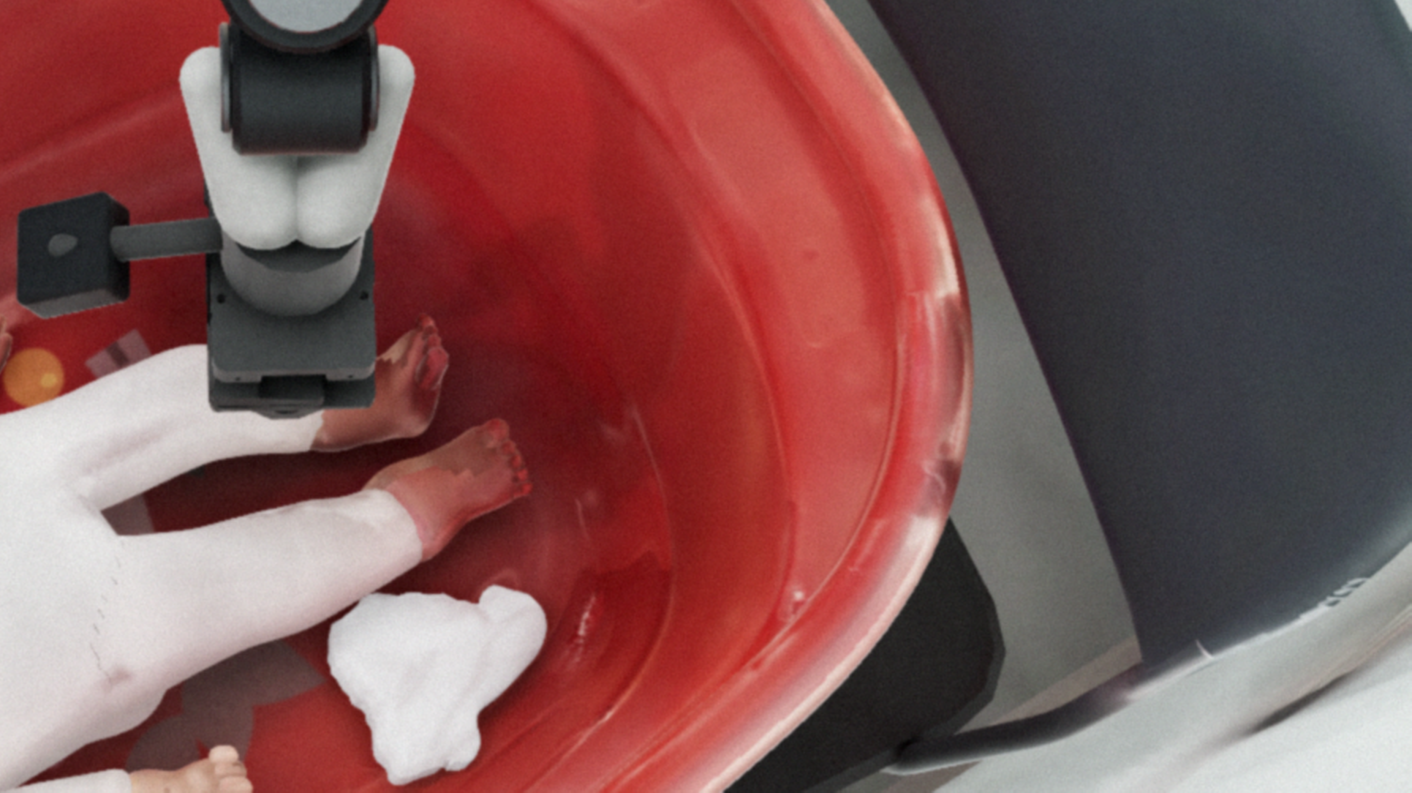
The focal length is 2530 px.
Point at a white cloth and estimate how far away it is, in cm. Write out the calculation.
Position in the image: (405, 643)
Endpoints: (434, 594), (444, 767)
Size in the image = sqrt((444 - 434)**2 + (767 - 594)**2) = 173 px
Real size ~ 7.7 cm
Distance from the camera = focal length * real size / size in the image = 2530 * 7.7 / 173 = 112.6 cm
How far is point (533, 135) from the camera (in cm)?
112.8
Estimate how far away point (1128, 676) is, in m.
0.993
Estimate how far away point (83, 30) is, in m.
1.122
